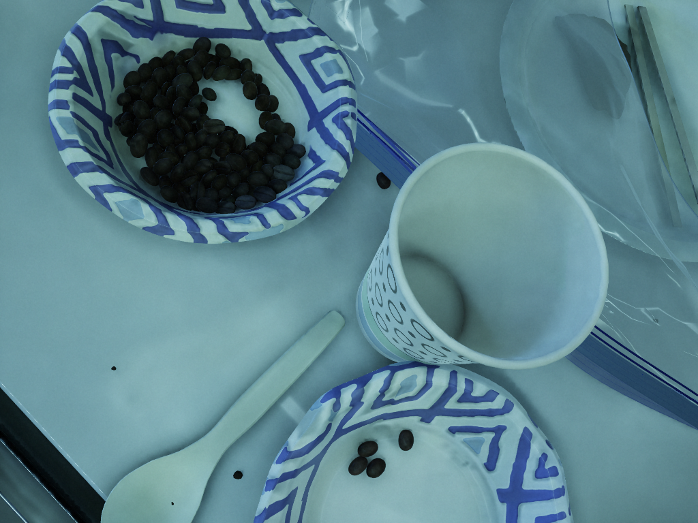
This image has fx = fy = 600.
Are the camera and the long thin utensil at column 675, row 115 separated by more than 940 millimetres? No.
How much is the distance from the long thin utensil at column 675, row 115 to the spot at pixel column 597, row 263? ~218 millimetres
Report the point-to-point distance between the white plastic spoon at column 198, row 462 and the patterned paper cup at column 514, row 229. Estimated: 182 millimetres.
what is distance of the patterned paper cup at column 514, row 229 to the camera Depth: 275 millimetres.
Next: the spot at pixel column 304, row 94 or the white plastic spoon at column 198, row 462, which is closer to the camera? The white plastic spoon at column 198, row 462.
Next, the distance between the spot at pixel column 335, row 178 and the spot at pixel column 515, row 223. Looks like 90 millimetres.
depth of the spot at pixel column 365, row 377 About 279 millimetres from the camera.
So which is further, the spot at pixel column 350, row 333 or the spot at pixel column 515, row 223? It's the spot at pixel column 350, row 333.
